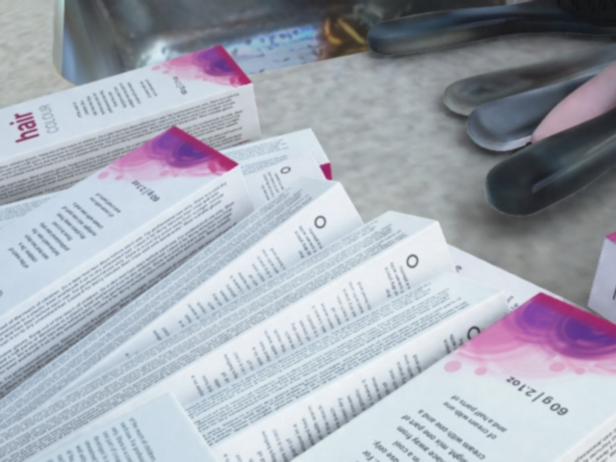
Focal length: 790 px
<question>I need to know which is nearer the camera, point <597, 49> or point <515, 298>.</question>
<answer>Point <515, 298></answer>
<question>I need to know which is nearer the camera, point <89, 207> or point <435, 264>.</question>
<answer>Point <435, 264></answer>
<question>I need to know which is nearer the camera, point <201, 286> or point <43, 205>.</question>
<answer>Point <201, 286></answer>
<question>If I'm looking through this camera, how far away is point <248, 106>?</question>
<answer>About 366 millimeters</answer>
